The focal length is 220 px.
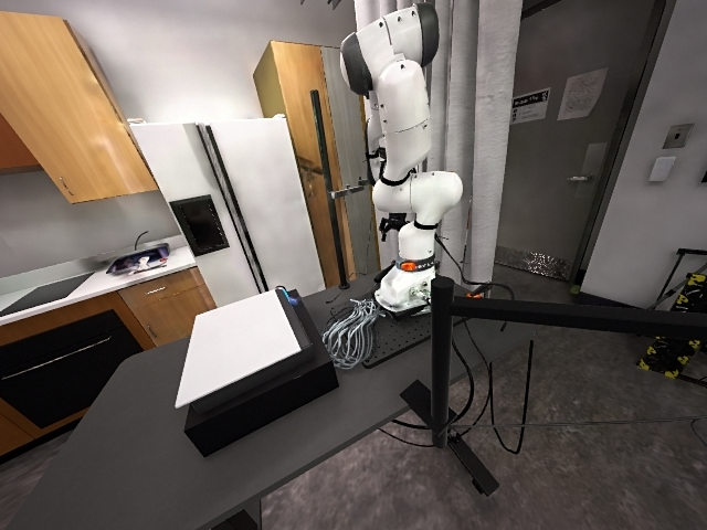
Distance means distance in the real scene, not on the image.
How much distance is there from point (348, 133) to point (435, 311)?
6.643ft

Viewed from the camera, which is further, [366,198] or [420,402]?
[366,198]

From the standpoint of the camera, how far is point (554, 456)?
102.4cm

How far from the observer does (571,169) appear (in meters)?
1.826

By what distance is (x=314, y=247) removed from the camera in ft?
6.267

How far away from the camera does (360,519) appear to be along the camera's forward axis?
37.04 inches

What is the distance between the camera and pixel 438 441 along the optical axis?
470mm

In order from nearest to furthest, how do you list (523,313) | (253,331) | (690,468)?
(523,313) < (253,331) < (690,468)

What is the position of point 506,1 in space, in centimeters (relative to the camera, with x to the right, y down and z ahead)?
(49.3, -85.0, 71.6)

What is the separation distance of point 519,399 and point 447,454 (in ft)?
1.767

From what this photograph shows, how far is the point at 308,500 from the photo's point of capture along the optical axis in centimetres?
101.9

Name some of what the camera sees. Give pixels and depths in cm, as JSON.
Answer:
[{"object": "kitchen drawer", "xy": [192, 279], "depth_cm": 160.1}, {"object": "black box", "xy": [219, 434], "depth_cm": 44.7}, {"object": "laptop", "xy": [280, 343], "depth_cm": 52.1}]

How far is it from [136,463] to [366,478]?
99.2 centimetres

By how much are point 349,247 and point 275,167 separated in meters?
1.021

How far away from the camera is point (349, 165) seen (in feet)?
6.647

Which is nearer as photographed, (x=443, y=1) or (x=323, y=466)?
(x=443, y=1)

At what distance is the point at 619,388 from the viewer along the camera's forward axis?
123.5 centimetres

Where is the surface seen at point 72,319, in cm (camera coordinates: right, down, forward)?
(-167.0, 32.5, 131.9)
